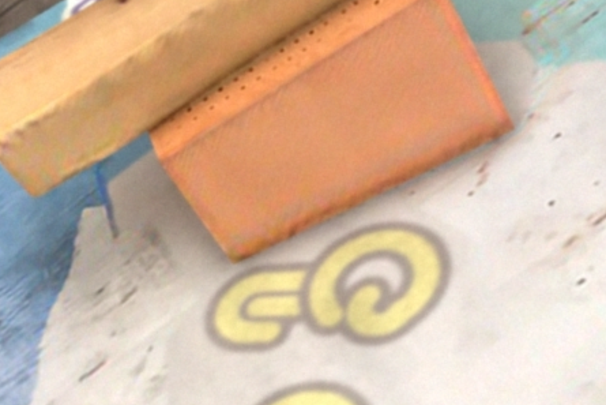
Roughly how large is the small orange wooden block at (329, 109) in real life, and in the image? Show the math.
True size ≈ 10.6 cm
Edge pixels: (178, 187), (469, 39)
Apparent size = √((469 − 178)² + (187 − 39)²) = 326 px
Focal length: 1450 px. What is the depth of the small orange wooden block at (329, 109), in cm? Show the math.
Distance from the camera = focal length × true size ÷ apparent size = 1450 × 10.6 ÷ 326 = 47.1 cm
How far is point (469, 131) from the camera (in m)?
0.48
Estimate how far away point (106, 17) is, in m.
0.48
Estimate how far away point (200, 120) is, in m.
0.47
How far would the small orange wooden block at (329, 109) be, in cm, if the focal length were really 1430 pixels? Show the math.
Distance from the camera = focal length × true size ÷ apparent size = 1430 × 10.6 ÷ 326 = 46.5 cm
